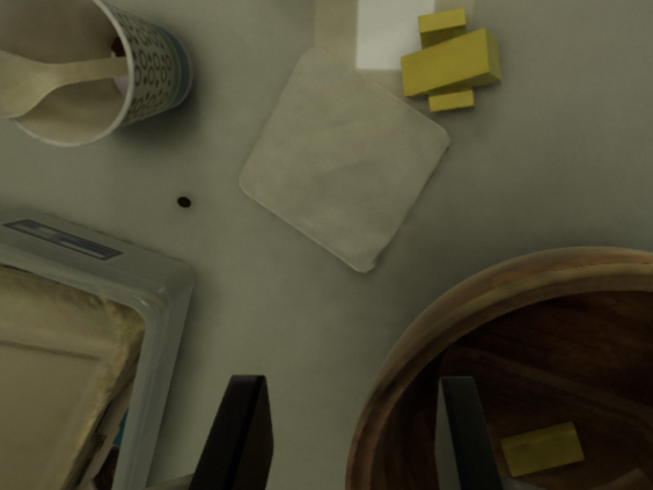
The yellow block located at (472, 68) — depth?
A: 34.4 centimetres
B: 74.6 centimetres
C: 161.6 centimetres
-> A
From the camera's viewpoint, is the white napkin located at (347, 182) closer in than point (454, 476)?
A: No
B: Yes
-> A
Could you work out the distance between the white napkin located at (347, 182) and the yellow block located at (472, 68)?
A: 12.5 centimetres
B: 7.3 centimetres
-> A
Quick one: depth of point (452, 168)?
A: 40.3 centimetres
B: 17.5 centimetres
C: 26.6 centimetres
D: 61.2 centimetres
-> A
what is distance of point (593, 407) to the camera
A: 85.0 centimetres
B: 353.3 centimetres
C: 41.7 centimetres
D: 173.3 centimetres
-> C
